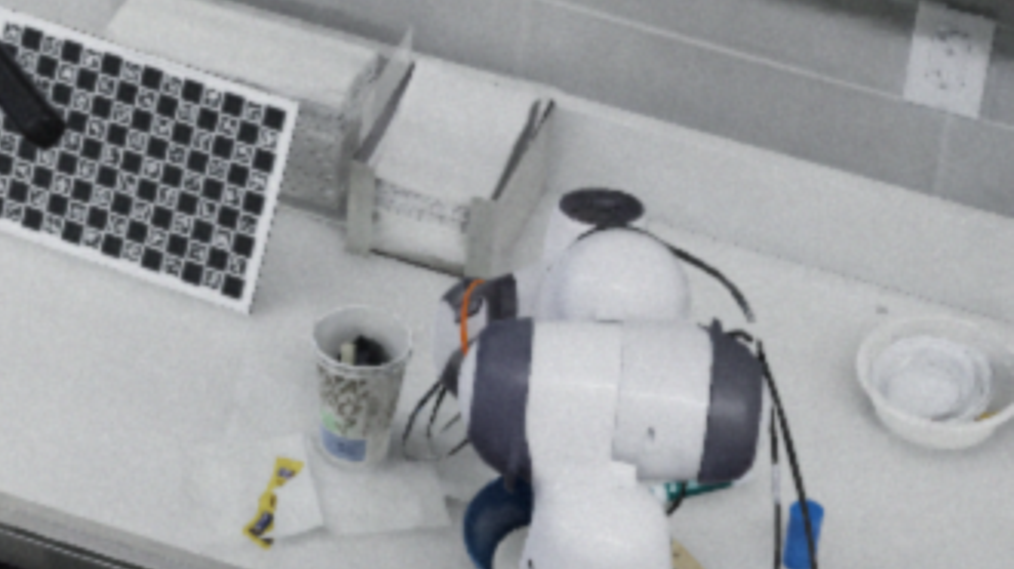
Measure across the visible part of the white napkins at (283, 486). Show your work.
Real span ≈ 22.0 cm
Edge pixels: (187, 494), (435, 475)
Span in pixels = √((435 - 187)² + (494 - 475)²) = 249 px
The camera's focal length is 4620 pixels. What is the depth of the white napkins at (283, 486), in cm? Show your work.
Distance = focal length × real span / span in pixels = 4620 × 22.0 / 249 = 408.2 cm
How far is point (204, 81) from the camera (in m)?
4.188
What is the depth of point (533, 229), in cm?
432.9
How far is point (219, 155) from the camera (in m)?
4.195
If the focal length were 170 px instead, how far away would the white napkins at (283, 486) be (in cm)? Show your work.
Distance = focal length × real span / span in pixels = 170 × 22.0 / 249 = 15.0 cm
